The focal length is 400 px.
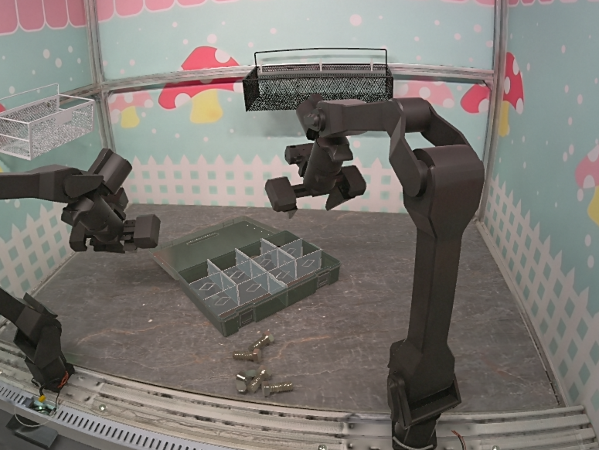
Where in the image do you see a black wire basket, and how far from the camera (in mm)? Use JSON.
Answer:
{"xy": [252, 76], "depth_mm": 983}

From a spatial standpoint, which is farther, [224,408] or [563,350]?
[563,350]

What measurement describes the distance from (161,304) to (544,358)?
0.773 metres

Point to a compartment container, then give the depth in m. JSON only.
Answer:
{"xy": [246, 295], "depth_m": 0.776}

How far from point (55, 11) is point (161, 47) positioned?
1.140ft

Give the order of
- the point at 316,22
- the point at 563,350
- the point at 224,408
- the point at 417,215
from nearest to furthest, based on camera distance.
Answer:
the point at 417,215 < the point at 224,408 < the point at 563,350 < the point at 316,22

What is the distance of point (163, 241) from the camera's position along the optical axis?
102.4cm

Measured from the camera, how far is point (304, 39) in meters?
1.009

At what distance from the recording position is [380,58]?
1.004m

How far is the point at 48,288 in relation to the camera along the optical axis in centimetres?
81.7

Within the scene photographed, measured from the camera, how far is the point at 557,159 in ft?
2.189

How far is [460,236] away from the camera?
0.390m

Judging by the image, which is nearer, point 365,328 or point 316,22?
point 365,328

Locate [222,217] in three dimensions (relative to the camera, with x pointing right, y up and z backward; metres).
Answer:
(-0.225, 0.022, -1.147)

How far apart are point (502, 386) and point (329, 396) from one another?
0.295 meters

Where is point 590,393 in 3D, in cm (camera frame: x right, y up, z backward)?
(48.5, -27.7, -48.8)

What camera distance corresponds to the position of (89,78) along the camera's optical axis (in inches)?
41.80

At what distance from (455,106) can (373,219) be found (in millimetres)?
404

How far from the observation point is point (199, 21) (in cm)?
101.5

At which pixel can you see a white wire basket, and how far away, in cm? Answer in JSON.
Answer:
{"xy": [65, 118], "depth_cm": 77.8}
